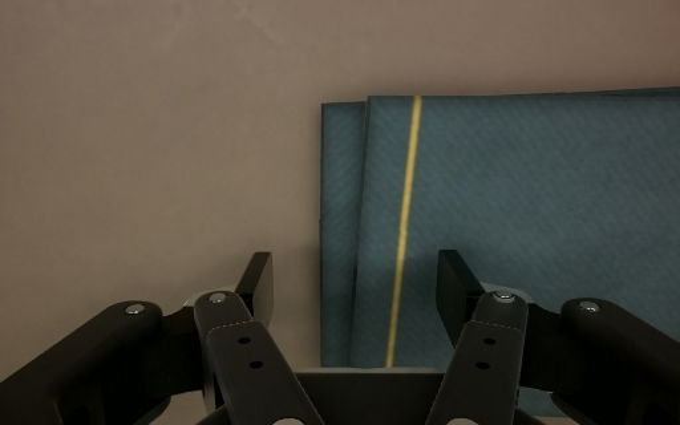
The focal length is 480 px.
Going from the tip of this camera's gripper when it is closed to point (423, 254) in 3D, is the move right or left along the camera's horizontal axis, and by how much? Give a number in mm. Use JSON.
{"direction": "right", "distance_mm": 24}

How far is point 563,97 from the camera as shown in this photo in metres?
0.156

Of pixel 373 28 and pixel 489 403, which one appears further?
pixel 373 28

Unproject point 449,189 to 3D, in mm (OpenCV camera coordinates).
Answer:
(37, -8, 164)

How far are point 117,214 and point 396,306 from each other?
109 millimetres

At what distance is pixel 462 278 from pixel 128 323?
0.087m

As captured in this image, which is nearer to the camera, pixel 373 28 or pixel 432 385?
pixel 432 385

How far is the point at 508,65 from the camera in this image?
0.528 feet

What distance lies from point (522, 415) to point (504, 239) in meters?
0.095

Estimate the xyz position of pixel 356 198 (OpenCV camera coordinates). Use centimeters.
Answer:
(0.6, -0.5, 17.0)

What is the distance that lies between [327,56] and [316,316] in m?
0.098

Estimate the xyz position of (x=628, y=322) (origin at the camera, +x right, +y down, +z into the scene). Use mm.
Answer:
(64, 24, 106)

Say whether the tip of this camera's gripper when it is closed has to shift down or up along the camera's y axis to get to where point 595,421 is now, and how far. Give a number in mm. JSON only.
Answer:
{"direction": "down", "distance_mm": 25}

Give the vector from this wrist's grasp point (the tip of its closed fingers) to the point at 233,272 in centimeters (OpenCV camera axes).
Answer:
(-4.6, 0.1, 1.4)

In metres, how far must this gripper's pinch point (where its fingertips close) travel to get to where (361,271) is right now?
0.004

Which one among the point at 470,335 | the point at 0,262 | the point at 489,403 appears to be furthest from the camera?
the point at 0,262

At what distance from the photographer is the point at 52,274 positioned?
0.607 ft

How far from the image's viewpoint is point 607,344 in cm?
10.3

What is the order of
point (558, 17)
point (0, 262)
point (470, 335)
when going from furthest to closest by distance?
1. point (0, 262)
2. point (558, 17)
3. point (470, 335)

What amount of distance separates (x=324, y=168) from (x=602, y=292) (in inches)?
4.37

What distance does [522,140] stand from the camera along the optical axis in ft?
0.522

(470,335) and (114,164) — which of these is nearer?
(470,335)

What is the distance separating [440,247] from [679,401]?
0.300 feet

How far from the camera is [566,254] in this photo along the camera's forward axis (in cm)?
17.1

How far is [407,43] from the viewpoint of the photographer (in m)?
0.159

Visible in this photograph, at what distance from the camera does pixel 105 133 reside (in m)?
0.169

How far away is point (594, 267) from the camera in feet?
0.566
